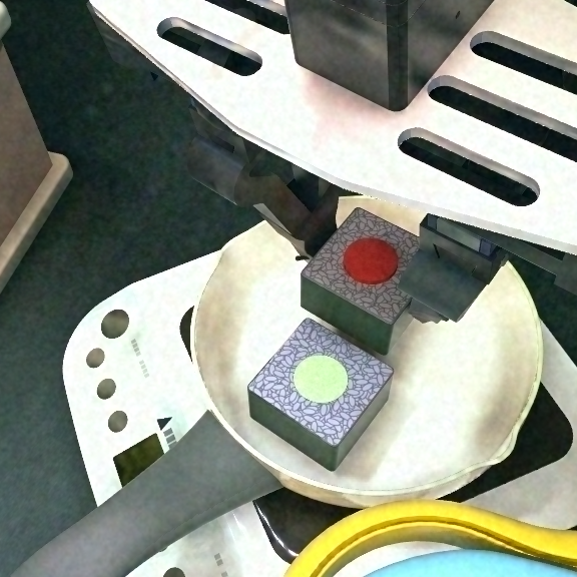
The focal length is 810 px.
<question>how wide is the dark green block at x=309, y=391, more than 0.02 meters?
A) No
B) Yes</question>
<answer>B) Yes</answer>
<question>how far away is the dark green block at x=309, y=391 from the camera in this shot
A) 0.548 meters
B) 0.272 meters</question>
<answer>B) 0.272 meters</answer>
